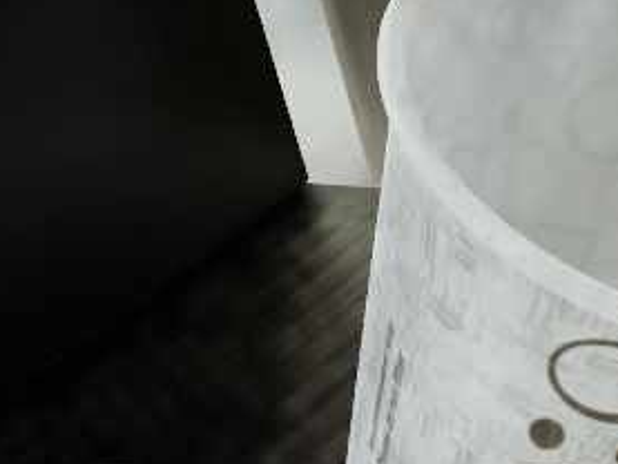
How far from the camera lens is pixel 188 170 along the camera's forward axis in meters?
0.407

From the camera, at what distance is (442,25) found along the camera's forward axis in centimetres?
22.4

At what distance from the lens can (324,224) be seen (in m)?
0.414

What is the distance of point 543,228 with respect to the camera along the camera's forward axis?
0.267m

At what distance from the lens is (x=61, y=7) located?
375mm

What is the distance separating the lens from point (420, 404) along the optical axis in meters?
0.213

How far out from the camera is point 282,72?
2.170 feet

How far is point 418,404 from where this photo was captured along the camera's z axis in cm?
21.3

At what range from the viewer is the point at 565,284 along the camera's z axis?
17.3 cm
